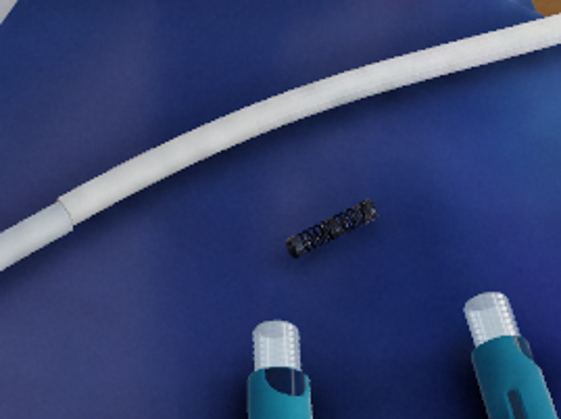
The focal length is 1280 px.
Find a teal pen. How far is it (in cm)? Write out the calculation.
Position in the image: (522, 415)
Opposite edges: (481, 390), (539, 371)
Apparent size = √((539 - 481)² + (390 - 371)²) = 61 px
Actual size ≈ 1.1 cm
Distance from the camera = focal length · actual size / apparent size = 1280 · 1.1 / 61 = 23.1 cm
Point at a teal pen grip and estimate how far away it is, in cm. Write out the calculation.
Position in the image: (272, 409)
Opposite edges: (248, 389), (310, 389)
Apparent size = 310 - 248 = 62 px
Actual size ≈ 1.1 cm
Distance from the camera = focal length · actual size / apparent size = 1280 · 1.1 / 62 = 22.7 cm
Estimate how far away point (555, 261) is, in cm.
25.1
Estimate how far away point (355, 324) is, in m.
0.242
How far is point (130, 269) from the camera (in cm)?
25.0
